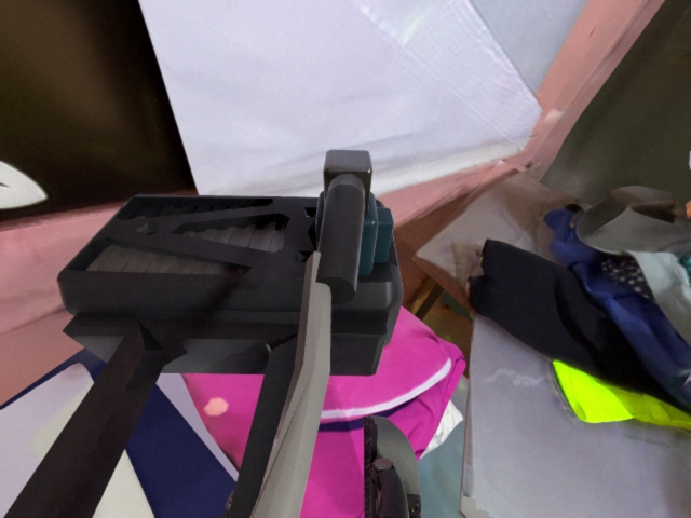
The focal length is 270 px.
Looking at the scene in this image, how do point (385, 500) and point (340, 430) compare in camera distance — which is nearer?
point (385, 500)

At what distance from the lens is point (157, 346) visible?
0.153 ft

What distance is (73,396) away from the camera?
0.622 feet

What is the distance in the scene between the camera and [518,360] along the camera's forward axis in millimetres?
368

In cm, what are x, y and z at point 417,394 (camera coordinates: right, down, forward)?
(5.2, 9.8, 19.5)

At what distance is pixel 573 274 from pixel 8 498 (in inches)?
25.05

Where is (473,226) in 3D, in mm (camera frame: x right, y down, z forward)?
(272, -70, 572)

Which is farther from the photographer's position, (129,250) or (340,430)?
(340,430)

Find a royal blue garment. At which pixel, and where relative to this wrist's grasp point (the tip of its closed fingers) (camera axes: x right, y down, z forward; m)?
[623,331], offset (0.381, -0.016, 0.199)

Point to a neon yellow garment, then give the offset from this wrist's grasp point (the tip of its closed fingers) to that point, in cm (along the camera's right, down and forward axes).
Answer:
(620,405), offset (34.6, 6.5, 16.9)

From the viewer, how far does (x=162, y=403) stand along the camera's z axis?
0.211 m

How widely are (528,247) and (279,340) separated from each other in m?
0.633

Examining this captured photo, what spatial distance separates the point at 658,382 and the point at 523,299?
164mm

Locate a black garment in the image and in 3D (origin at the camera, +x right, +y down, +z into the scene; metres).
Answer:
(553, 329), at (0.293, 0.100, 0.380)

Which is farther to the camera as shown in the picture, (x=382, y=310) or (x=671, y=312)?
(x=671, y=312)

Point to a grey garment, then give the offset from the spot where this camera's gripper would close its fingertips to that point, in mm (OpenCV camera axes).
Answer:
[632, 233], offset (455, -154, 258)

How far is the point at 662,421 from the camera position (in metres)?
0.329

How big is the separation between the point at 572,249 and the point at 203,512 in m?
0.608

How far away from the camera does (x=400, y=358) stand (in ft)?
0.697

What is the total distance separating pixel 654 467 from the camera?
1.011 feet

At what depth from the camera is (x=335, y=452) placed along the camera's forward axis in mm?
168
